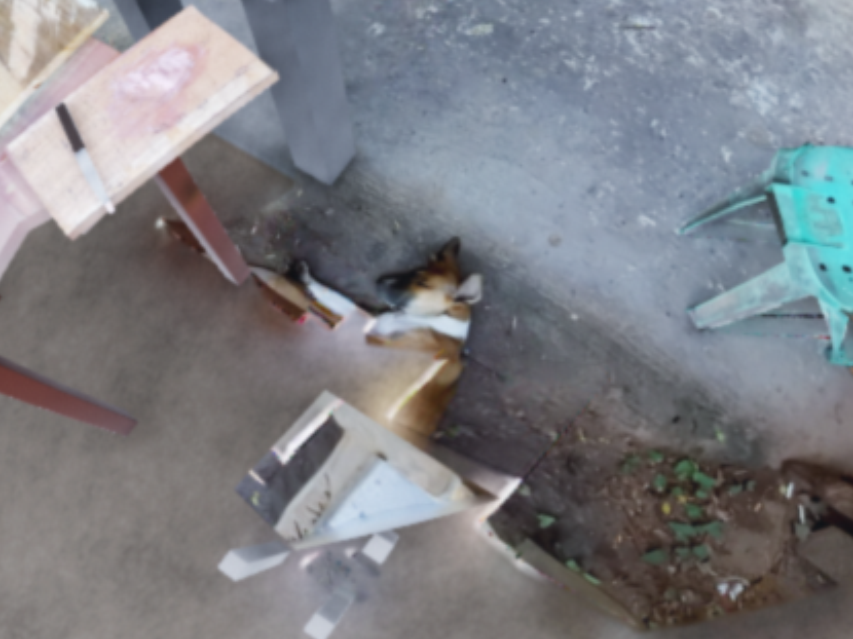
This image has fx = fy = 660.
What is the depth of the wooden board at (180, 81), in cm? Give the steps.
Real size: about 26.2 cm
Opposite edges: (88, 153), (235, 39)
Size in the image = sqrt((235 - 88)^2 + (153 - 39)^2) = 186 px
Distance from the camera = focal length * real size / size in the image = 660 * 26.2 / 186 = 93.0 cm
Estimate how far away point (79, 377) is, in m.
1.608
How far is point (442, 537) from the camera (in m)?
1.363
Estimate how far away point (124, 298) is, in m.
1.687
